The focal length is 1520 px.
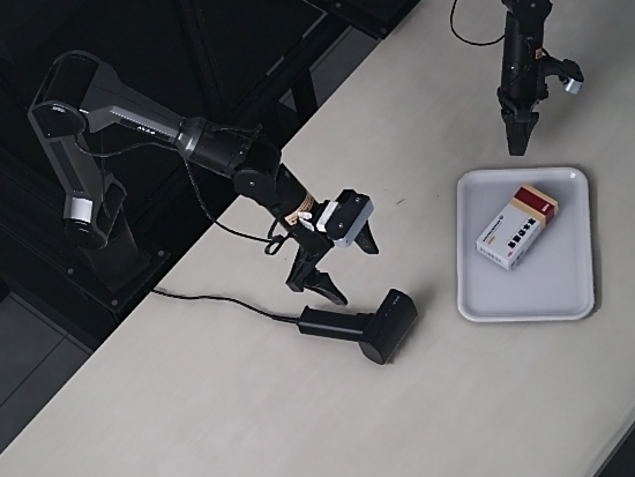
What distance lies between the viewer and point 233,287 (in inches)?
90.07

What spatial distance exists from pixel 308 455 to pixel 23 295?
3.800 feet

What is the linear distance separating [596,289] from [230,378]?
0.548m

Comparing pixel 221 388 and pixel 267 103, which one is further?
pixel 267 103

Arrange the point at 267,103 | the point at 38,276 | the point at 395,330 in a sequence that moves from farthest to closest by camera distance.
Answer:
the point at 38,276 → the point at 267,103 → the point at 395,330

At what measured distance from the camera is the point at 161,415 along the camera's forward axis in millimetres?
2193

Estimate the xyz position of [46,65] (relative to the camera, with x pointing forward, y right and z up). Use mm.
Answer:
(2566, -456, 292)

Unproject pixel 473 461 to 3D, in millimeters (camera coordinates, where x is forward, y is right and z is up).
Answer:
(2094, 216, -308)

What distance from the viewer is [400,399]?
215.7 cm

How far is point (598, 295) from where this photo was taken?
220.2 cm

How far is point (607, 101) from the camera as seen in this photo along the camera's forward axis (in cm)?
237.4

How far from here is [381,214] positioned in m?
2.321

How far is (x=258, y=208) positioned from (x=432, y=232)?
27.5 centimetres

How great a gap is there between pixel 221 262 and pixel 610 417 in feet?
2.060

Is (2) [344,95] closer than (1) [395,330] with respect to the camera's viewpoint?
No

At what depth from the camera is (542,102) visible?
7.839 ft

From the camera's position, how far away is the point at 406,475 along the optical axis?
6.878 ft

